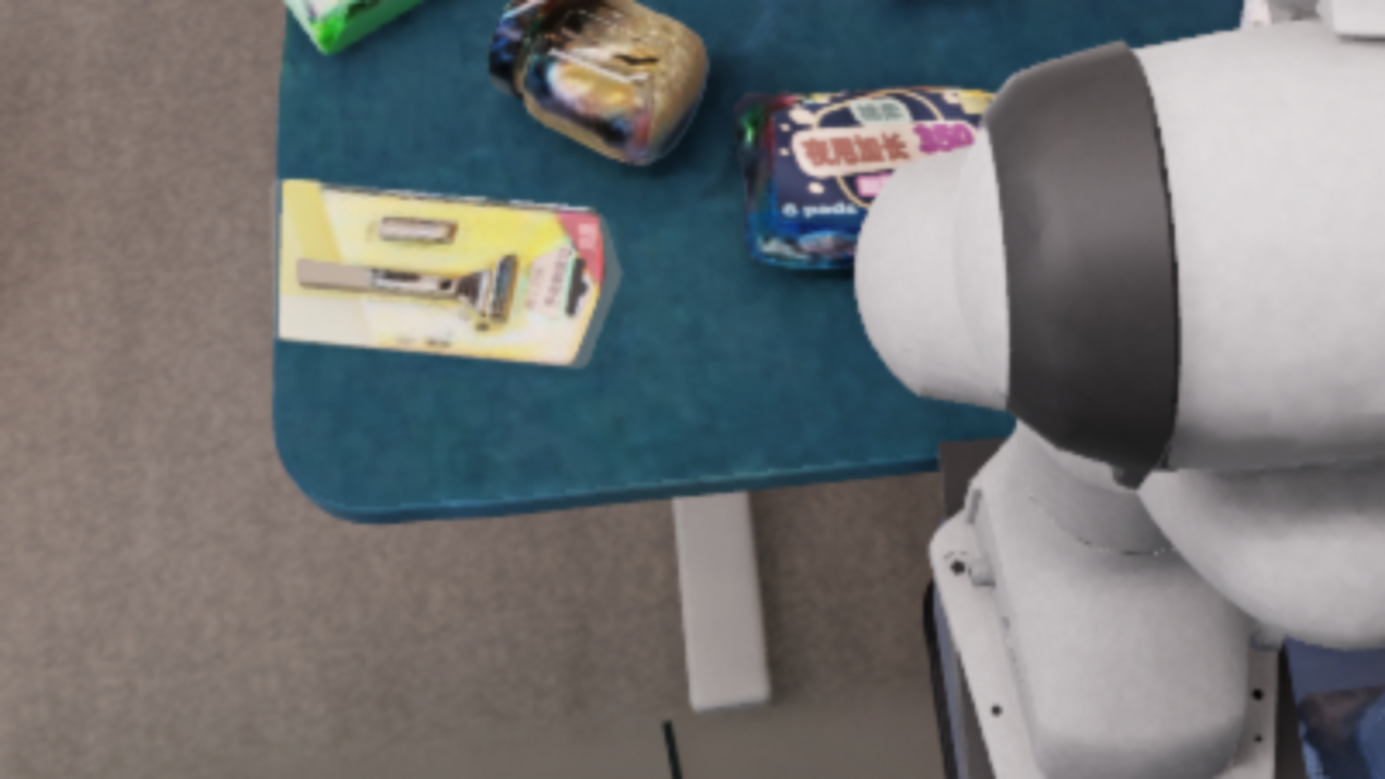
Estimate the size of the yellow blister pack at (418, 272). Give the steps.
Real span ≈ 20.4 cm
Edge pixels: (272, 259), (616, 290)
Span in pixels = √((616 − 272)² + (290 − 259)²) = 345 px
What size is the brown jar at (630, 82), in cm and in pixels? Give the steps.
Real span ≈ 10.9 cm
Edge pixels: (527, 31), (692, 113)
Span in pixels = √((692 − 527)² + (113 − 31)²) = 184 px
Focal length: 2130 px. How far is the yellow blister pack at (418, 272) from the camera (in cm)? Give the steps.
Distance = focal length × real span ÷ span in pixels = 2130 × 20.4 ÷ 345 = 125.9 cm
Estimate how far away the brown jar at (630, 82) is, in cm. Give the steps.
Distance = focal length × real span ÷ span in pixels = 2130 × 10.9 ÷ 184 = 126.2 cm
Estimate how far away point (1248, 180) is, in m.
0.486
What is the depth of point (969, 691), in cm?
109.9
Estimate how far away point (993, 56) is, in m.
1.310
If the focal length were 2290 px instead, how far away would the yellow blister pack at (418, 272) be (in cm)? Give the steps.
Distance = focal length × real span ÷ span in pixels = 2290 × 20.4 ÷ 345 = 135.4 cm
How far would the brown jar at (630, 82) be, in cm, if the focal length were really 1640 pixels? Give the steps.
Distance = focal length × real span ÷ span in pixels = 1640 × 10.9 ÷ 184 = 97.2 cm
